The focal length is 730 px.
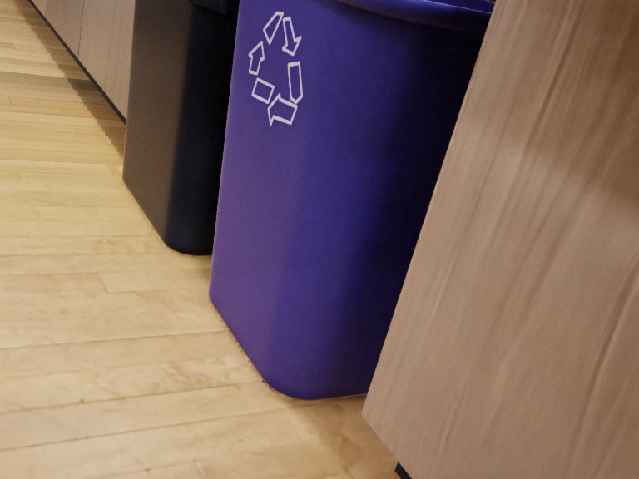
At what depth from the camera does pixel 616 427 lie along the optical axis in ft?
1.65

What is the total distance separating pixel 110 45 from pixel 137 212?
44.8 centimetres

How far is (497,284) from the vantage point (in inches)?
23.48

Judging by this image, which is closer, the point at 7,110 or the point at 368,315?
the point at 368,315

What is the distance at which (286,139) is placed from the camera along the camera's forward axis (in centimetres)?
83.2

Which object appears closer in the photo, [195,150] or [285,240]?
[285,240]

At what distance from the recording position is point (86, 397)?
0.83m

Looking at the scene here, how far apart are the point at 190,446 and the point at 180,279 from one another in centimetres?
37.2

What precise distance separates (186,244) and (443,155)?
53.7 centimetres

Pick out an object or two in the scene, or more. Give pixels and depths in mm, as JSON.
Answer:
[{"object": "cabinet door", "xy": [64, 10], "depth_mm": 1904}]

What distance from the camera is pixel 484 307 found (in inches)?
23.99

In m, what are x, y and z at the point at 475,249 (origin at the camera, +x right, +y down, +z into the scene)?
(0.132, 0.009, 0.618)

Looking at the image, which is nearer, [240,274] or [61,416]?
[61,416]

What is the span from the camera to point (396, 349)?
0.71 meters

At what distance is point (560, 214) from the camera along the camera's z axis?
54.2cm

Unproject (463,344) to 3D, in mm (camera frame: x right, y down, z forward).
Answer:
(125, 91, 631)

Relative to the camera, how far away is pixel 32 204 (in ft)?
4.07

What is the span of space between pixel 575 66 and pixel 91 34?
4.574ft
